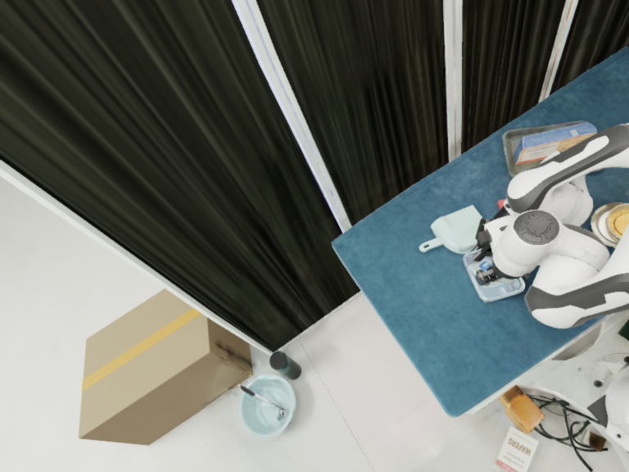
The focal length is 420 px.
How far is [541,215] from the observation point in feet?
2.45

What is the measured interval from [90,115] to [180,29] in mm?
216

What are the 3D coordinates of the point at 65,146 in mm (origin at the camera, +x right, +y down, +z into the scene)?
(-436, -157, 742)

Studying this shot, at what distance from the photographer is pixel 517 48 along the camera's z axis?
1.37 m

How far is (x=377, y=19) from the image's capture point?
0.98 m

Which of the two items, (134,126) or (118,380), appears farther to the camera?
(118,380)

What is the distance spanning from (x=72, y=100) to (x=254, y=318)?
3.264 feet

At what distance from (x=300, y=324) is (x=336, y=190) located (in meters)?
0.72

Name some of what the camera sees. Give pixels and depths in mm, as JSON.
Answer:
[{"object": "blue basin", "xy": [269, 420], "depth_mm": 1813}, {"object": "light green dustpan", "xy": [463, 231], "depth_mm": 1204}, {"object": "dark flask", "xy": [286, 364], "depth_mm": 1697}, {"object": "snack box", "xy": [518, 446], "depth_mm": 1519}, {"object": "carton", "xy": [161, 360], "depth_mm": 1590}]

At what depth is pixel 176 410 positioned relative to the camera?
70.08 inches

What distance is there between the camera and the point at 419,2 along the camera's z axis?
1024mm

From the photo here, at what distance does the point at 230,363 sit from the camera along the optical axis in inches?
67.63

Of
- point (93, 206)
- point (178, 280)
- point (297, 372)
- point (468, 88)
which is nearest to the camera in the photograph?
point (93, 206)

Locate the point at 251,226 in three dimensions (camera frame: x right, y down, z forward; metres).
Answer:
(-0.174, -0.026, 1.174)

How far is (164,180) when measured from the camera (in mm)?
911

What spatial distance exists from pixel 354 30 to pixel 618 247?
696mm

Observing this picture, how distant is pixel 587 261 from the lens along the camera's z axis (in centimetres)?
73.2

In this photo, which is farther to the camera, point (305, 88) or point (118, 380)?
point (118, 380)
